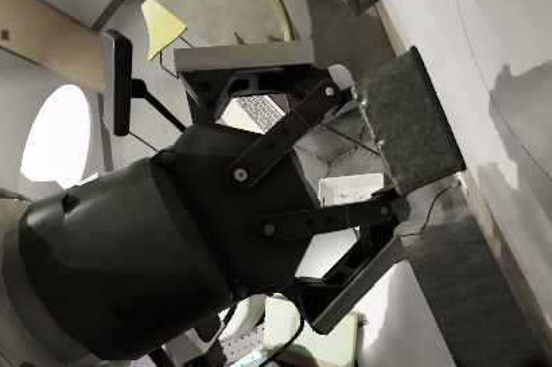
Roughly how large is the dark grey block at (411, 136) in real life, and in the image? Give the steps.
True size: about 4.8 cm
Edge pixels: (382, 66), (431, 182)
Size in the image = sqrt((431 - 382)^2 + (182 - 66)^2) = 126 px
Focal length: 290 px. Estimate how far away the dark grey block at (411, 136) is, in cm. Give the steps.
Depth = focal length * true size / size in the image = 290 * 4.8 / 126 = 11.0 cm
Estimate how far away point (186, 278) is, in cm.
10.2
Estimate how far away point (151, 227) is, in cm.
9.6
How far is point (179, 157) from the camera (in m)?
0.122
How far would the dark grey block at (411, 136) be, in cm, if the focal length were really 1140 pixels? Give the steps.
Depth = focal length * true size / size in the image = 1140 * 4.8 / 126 = 43.4 cm
